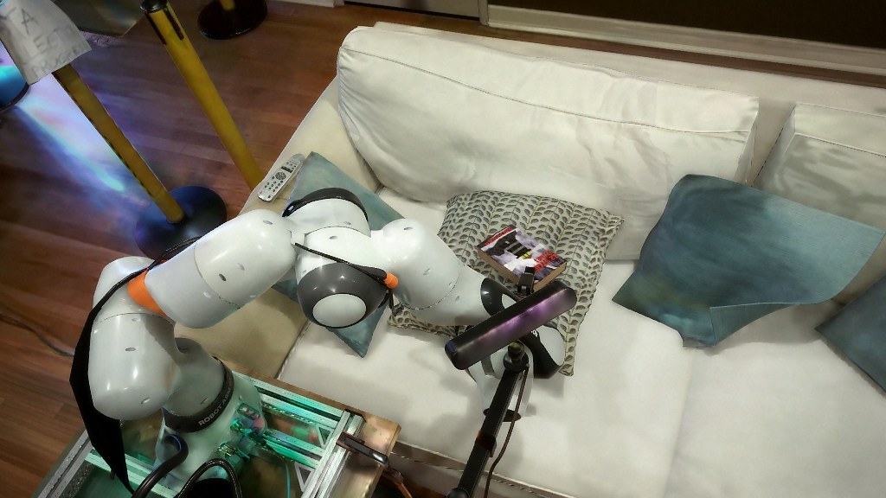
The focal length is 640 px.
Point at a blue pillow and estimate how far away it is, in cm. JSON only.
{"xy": [709, 263], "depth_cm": 139.0}
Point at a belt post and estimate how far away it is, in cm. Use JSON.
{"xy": [46, 40], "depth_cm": 177.7}
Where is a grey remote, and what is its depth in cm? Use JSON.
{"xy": [275, 184], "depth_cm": 164.5}
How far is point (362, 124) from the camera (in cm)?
175.1
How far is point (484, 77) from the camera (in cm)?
155.6
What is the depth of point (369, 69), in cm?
161.4
